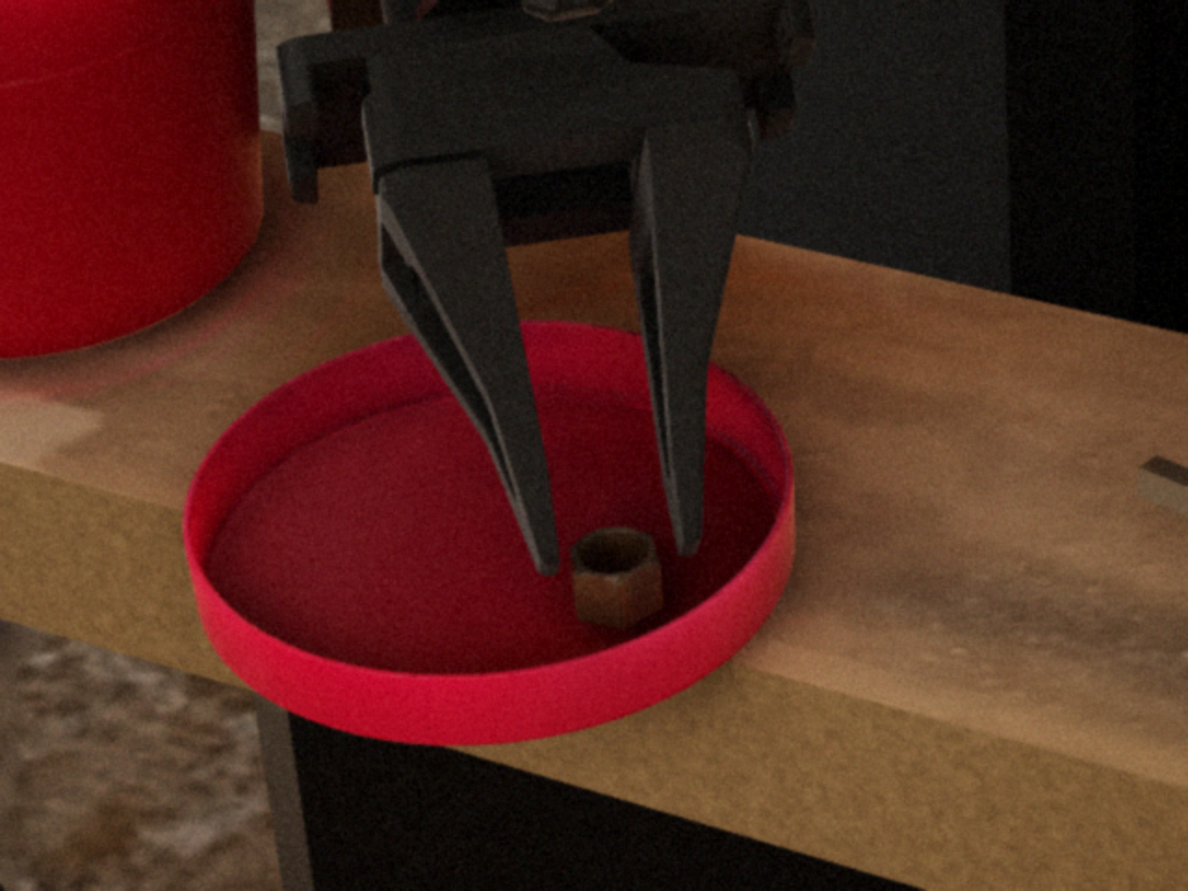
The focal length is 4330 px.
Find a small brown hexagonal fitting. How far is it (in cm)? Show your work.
Location: (606, 570)
Edges: (610, 527), (620, 627)
Size in the image = sqrt((620 - 610)^2 + (627 - 527)^2) = 100 px
True size ≈ 2.0 cm
Distance from the camera = focal length * true size / size in the image = 4330 * 2.0 / 100 = 86.6 cm
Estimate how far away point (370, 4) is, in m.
0.862
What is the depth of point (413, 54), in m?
0.812
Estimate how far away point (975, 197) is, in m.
1.778
